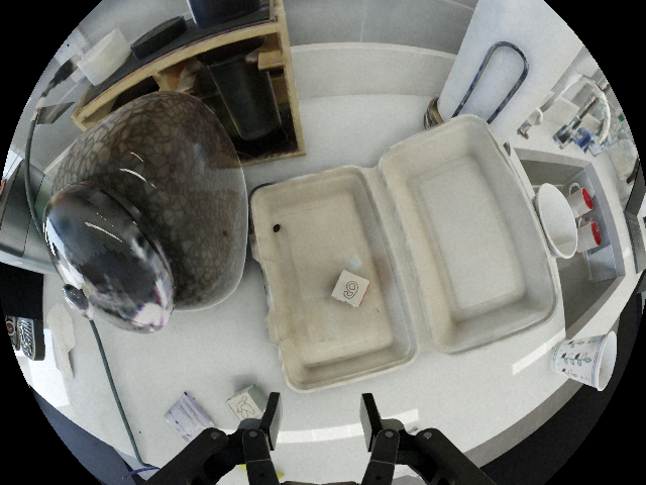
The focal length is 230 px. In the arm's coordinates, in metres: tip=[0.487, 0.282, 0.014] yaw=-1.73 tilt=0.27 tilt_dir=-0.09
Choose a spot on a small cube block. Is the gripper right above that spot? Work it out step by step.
Small cube block: pixel (351, 283)
Going straight down, the gripper lands at: (323, 364)
Error right in the picture ≈ 0.028 m
Error up in the picture ≈ 0.090 m
Picture right, in the arm's axes = (cos(yaw), sin(yaw)) = (cos(-1.73), sin(-1.73)) = (-0.159, -0.987)
Picture up, in the arm's axes = (-sin(yaw), cos(yaw)) = (0.987, -0.159)
Move = error right · picture right + error up · picture up = 0.028 · (-0.159, -0.987) + 0.090 · (0.987, -0.159) = (0.084, -0.042) m
Target = tip + move = (0.487, 0.282) + (0.084, -0.042) = (0.571, 0.240) m
Distance to move = √(0.084² + (-0.042)²) = 0.094 m
Lined up (within 0.02 m)? 0.094 ≥ 0.02, so no
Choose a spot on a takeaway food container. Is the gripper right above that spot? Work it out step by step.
Takeaway food container: pixel (452, 186)
Going straight down, the gripper lands at: (323, 364)
Error right in the picture ≈ 0.161 m
Error up in the picture ≈ 0.203 m
Picture right, in the arm's axes = (cos(yaw), sin(yaw)) = (cos(-1.73), sin(-1.73)) = (-0.159, -0.987)
Picture up, in the arm's axes = (-sin(yaw), cos(yaw)) = (0.987, -0.159)
Move = error right · picture right + error up · picture up = 0.161 · (-0.159, -0.987) + 0.203 · (0.987, -0.159) = (0.175, -0.191) m
Target = tip + move = (0.487, 0.282) + (0.175, -0.191) = (0.662, 0.091) m
Distance to move = √(0.175² + (-0.191)²) = 0.259 m
Lined up (within 0.02 m)? 0.259 ≥ 0.02, so no
